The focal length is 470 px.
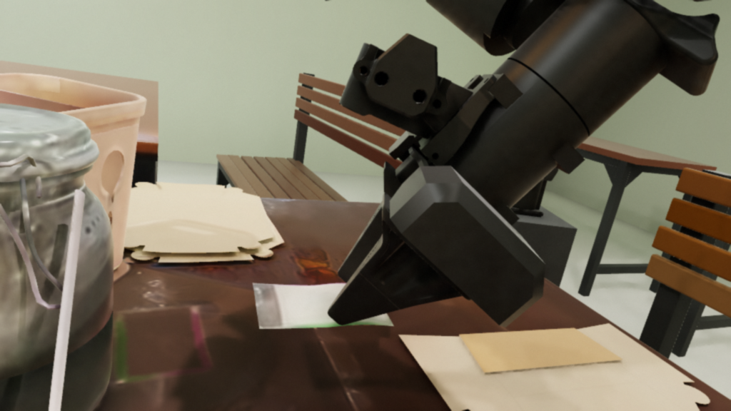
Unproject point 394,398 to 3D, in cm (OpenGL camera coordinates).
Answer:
(1.7, -11.5, -28.1)

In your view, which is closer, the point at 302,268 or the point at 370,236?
the point at 370,236

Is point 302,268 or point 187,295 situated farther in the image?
point 302,268

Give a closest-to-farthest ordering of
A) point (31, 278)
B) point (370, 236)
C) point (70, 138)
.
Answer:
point (31, 278) → point (70, 138) → point (370, 236)

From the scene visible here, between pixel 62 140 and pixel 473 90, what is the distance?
0.180 metres

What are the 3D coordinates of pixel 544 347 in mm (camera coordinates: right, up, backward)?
(135, -108, -358)

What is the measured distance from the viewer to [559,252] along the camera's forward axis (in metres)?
0.746

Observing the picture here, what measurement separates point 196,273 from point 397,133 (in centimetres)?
96.4

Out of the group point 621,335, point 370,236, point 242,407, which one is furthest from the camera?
point 621,335

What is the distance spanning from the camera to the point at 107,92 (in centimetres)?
35.4

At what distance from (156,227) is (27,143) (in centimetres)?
28.4

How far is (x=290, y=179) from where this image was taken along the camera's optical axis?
1.787 metres

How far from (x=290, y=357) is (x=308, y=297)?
0.195 feet

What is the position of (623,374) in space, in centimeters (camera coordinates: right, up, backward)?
(18.7, -12.3, -34.3)

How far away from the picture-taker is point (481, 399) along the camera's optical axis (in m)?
0.290

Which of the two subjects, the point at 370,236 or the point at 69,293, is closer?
the point at 69,293

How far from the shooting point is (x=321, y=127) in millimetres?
1791

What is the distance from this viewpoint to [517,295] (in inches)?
6.69

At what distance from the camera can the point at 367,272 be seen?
0.754 feet

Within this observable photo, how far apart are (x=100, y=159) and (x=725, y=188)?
0.831m

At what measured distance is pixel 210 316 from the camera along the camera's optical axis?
33.2 cm

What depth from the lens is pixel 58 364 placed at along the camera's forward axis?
0.517ft

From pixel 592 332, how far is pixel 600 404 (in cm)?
10.5
